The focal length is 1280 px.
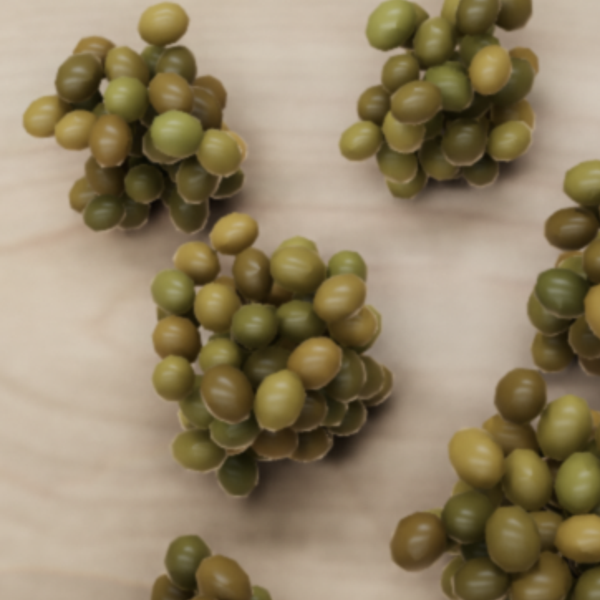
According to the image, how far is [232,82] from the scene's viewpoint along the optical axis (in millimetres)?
141

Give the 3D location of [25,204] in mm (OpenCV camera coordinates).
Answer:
(-30, -10, 140)

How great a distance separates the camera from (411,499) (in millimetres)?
118

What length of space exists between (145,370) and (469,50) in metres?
0.044

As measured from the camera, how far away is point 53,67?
0.483 ft

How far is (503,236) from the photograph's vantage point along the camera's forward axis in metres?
0.127

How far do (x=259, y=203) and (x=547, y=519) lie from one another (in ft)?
0.166

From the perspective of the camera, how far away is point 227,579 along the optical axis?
0.330ft

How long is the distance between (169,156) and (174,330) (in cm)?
2.1

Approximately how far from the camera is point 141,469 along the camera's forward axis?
0.124 m

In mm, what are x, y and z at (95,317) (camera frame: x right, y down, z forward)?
(-21, 2, 132)

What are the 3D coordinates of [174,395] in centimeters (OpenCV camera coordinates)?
(-1.1, 0.8, 10.8)

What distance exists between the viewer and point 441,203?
130 millimetres

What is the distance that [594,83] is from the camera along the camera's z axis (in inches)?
5.22

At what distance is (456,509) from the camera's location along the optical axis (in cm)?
9.7
